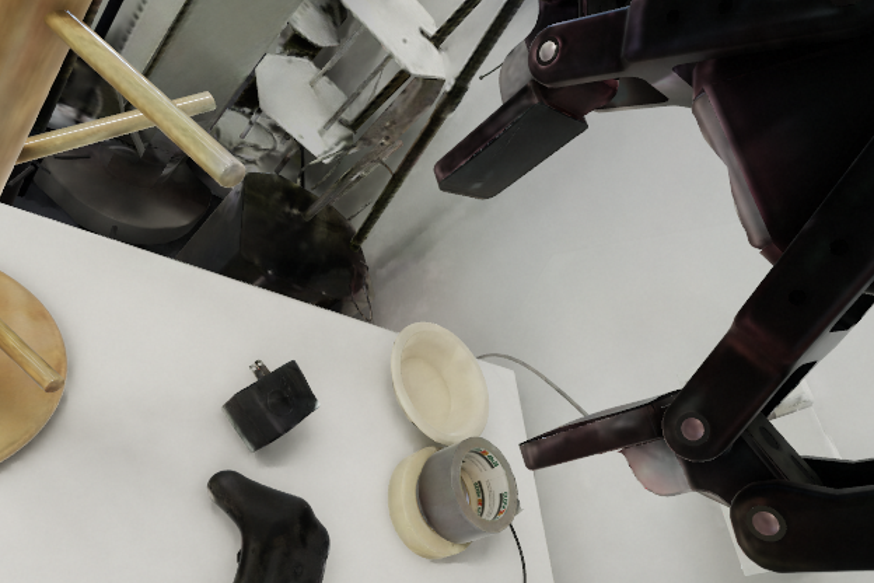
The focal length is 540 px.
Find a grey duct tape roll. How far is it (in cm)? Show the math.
Pixel: (450, 520)
Endpoints: (448, 446), (486, 536)
Span in pixels = √((486 − 448)² + (536 − 446)²) = 98 px
Real span ≈ 9.9 cm
Distance from the camera = focal length × real span ÷ span in pixels = 540 × 9.9 ÷ 98 = 54.6 cm
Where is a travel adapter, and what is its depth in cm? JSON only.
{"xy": [251, 411], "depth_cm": 44.7}
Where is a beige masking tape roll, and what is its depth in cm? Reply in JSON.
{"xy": [401, 499], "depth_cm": 55.1}
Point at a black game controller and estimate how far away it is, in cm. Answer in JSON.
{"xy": [292, 579], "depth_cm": 41.2}
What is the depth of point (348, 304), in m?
1.08
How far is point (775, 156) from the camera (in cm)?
9.2
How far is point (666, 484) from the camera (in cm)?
10.9
